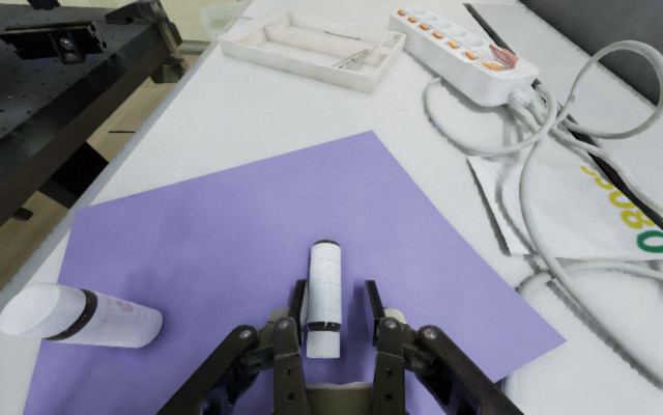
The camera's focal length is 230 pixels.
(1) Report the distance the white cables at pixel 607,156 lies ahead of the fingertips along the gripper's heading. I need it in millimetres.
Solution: 117 mm.
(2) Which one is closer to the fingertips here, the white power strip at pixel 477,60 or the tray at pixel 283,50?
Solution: The white power strip.
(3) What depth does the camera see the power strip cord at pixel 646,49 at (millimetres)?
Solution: 233 mm.
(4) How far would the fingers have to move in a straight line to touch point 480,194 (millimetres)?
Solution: 186 mm.
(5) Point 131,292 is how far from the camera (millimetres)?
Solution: 175 mm.
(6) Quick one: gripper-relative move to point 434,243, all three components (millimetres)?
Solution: 89 mm to the right, 16 mm up, 43 mm forward.
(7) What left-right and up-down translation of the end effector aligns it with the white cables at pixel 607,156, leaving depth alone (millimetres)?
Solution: 305 mm to the right, 87 mm up.
